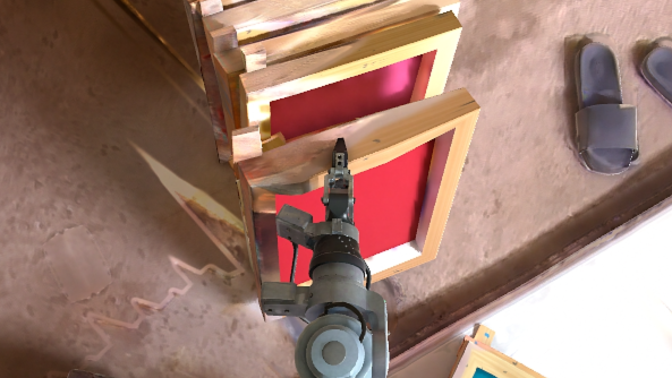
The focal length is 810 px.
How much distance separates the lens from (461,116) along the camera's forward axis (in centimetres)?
110.6

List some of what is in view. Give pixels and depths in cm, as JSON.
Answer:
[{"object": "dark grey slipper", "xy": [598, 89], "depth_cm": 164.1}]

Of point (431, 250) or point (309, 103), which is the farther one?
point (431, 250)

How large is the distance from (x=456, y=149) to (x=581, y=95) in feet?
1.833

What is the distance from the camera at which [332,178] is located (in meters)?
1.022

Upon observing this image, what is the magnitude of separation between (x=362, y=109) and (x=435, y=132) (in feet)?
0.635

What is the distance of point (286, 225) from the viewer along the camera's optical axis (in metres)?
1.008

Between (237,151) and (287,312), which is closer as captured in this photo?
(287,312)

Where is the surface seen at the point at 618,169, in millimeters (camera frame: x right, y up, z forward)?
(554, 39, 1598)

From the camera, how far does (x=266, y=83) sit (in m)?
1.069

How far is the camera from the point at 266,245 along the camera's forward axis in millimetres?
1194

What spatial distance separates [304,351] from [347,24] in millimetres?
475

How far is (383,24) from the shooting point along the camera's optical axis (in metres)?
1.135

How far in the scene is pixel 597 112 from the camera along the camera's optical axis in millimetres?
1582

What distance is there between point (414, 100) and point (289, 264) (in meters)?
0.339

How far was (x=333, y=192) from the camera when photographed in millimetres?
1002

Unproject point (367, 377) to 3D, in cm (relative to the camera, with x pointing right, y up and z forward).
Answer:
(3.5, -21.0, 90.1)

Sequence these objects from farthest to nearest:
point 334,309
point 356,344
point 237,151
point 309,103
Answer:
point 309,103 > point 237,151 > point 334,309 > point 356,344
